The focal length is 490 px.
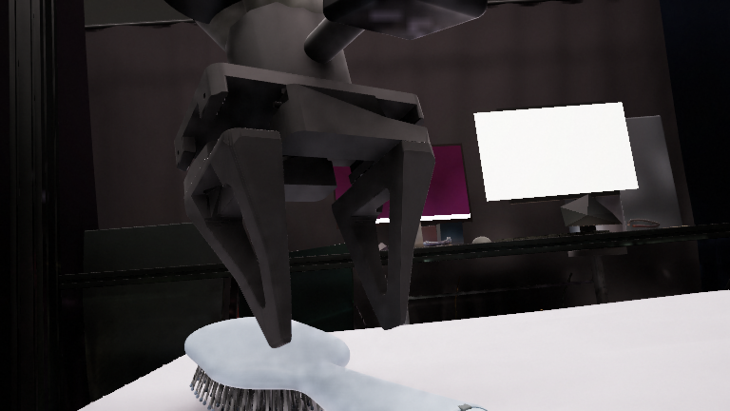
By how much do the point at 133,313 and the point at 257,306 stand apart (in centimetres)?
151.8

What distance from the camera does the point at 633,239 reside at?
1.307 meters

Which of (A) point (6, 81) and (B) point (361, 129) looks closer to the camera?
(B) point (361, 129)

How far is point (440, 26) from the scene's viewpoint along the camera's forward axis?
0.569 ft

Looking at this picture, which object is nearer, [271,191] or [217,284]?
[271,191]

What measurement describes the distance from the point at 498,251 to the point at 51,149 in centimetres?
120.4

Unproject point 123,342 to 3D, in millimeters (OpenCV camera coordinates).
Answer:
(-741, 421, 1511)

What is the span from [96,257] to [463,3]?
65.03 inches

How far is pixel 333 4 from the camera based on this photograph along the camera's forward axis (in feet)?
0.543

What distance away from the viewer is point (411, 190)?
0.215 metres

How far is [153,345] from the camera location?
151.4 cm

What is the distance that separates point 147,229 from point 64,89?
528mm

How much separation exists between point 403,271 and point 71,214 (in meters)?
1.643

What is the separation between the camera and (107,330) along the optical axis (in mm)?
1514

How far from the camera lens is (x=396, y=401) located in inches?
6.27

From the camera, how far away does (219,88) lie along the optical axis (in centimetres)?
18.0

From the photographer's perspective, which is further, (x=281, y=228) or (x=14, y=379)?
(x=14, y=379)

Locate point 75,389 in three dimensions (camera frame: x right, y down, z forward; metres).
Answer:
(-0.891, 0.566, 1.520)

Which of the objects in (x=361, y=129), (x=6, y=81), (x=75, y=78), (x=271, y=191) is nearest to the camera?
(x=271, y=191)

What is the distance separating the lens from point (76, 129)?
1.601m

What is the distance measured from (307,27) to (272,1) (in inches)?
0.80

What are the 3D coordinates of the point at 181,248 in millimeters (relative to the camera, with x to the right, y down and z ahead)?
(-579, 136, 1555)

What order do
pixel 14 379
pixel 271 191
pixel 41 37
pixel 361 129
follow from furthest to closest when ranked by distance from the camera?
1. pixel 41 37
2. pixel 14 379
3. pixel 361 129
4. pixel 271 191
